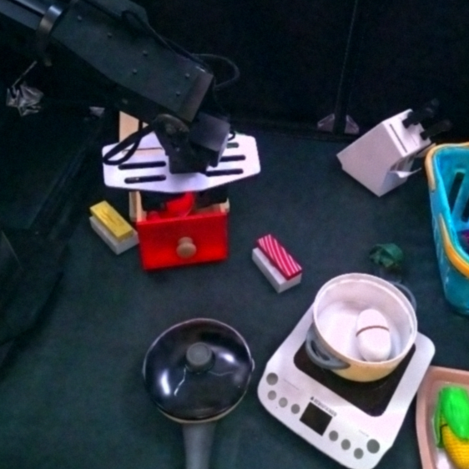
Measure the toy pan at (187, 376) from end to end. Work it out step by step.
Real size ≈ 11.8 cm
Edges: (142, 369), (252, 369)
Size in the image = 252 − 142 = 110 px
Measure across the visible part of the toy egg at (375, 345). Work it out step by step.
Real size ≈ 3.6 cm
Edges: (358, 345), (391, 345)
Size in the image = 391 − 358 = 33 px
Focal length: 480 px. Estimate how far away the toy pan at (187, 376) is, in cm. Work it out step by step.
Depth = focal length × real size ÷ size in the image = 480 × 11.8 ÷ 110 = 51.5 cm
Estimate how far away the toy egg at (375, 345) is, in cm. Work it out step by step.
Depth = focal length × real size ÷ size in the image = 480 × 3.6 ÷ 33 = 52.4 cm
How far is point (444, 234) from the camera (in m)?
0.584
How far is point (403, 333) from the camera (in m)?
0.552
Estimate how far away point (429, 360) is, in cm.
55.8
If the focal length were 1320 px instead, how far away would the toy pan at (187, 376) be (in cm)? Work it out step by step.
Depth = focal length × real size ÷ size in the image = 1320 × 11.8 ÷ 110 = 141.6 cm
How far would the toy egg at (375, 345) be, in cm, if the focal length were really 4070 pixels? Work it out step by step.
Depth = focal length × real size ÷ size in the image = 4070 × 3.6 ÷ 33 = 444.0 cm
